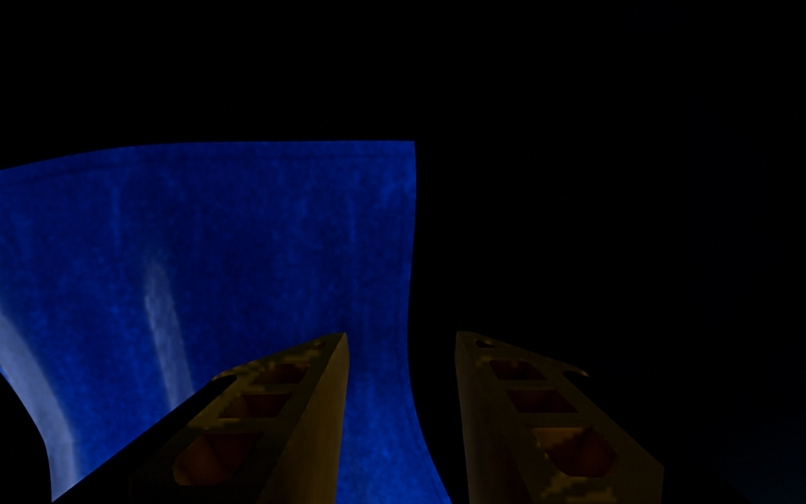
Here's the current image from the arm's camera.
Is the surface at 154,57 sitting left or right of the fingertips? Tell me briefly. From what I can see, left.
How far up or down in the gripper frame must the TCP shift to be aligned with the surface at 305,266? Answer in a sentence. It's 2.2 centimeters up.
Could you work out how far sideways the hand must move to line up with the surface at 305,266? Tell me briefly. Close to 3.4 centimeters left.
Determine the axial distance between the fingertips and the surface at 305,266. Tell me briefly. 1.3 centimeters.
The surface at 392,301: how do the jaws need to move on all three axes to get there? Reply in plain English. 0.3 centimeters left, 1.0 centimeters up and 0.9 centimeters forward from the fingertips.
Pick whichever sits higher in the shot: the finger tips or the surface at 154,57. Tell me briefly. The surface at 154,57 is higher in the shot.
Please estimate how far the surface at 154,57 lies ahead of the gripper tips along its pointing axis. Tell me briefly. Something like 4.0 centimeters.
